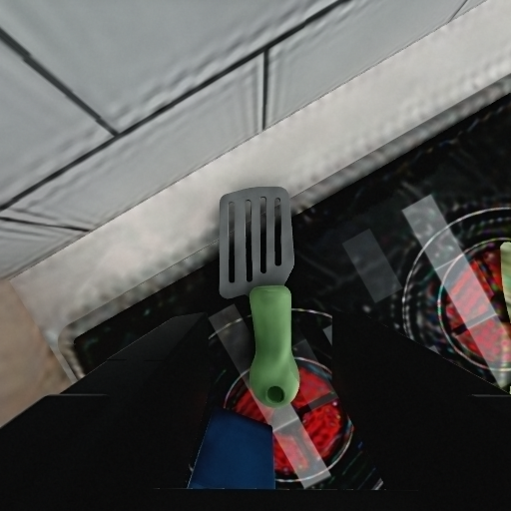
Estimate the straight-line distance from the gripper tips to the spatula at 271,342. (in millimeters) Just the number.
11

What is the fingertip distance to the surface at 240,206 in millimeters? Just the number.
58

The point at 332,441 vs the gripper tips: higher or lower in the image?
lower

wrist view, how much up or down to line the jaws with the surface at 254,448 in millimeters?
down 46

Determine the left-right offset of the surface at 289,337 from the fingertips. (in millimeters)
right 9

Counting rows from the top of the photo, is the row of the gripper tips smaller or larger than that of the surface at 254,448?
smaller

